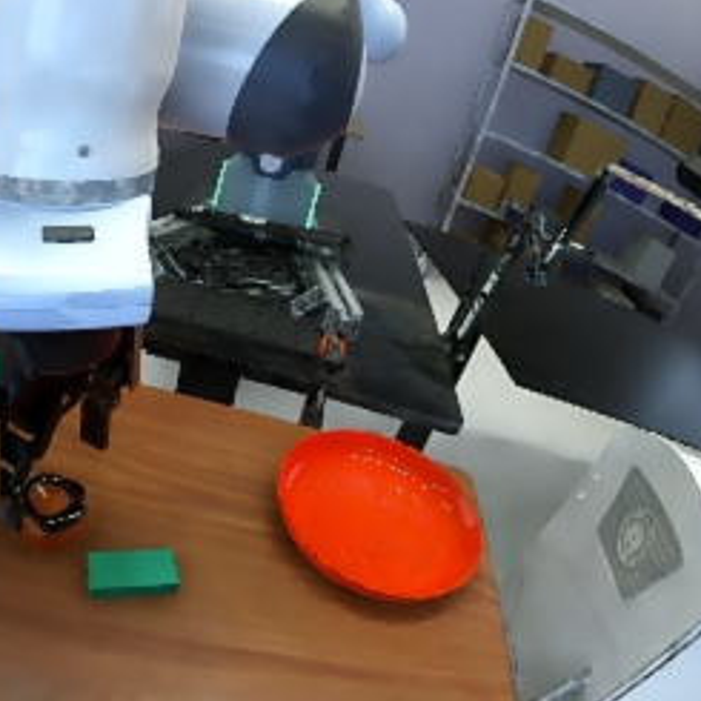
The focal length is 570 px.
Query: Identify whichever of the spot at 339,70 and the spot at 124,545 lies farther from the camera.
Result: The spot at 124,545.
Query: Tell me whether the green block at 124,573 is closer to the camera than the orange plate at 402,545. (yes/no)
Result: Yes.
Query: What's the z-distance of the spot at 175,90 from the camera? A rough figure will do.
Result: 0.26 meters.
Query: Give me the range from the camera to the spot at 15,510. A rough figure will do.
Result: 0.28 meters.
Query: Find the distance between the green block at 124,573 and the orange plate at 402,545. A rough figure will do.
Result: 0.23 meters.
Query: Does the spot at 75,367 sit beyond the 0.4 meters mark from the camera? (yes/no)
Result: No.
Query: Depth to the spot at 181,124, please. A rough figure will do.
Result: 0.29 meters.
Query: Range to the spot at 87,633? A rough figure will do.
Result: 0.29 meters.
